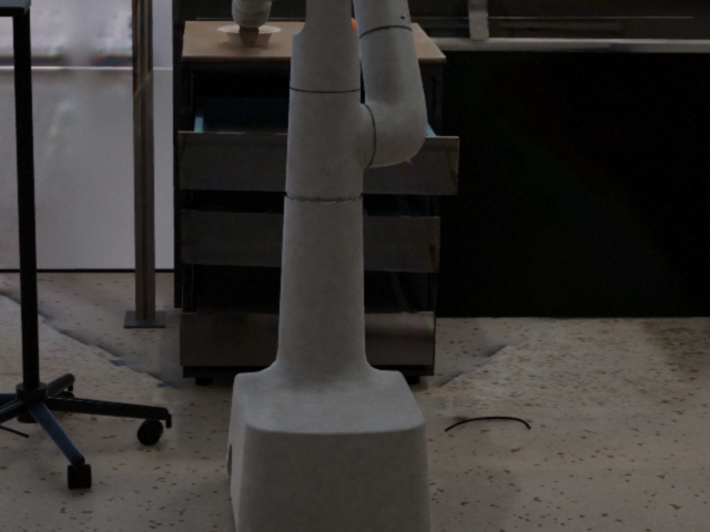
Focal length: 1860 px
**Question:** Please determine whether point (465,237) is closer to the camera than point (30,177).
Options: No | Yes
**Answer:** No

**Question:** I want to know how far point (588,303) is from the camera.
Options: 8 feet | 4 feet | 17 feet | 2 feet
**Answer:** 17 feet

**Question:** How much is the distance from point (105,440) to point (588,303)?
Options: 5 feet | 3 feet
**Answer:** 5 feet

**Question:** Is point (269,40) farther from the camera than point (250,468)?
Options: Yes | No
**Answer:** Yes

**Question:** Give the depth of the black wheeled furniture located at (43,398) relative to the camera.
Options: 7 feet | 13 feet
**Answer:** 13 feet

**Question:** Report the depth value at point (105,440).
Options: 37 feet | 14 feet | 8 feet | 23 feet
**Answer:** 14 feet

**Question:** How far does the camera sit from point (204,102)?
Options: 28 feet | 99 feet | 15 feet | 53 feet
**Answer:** 15 feet

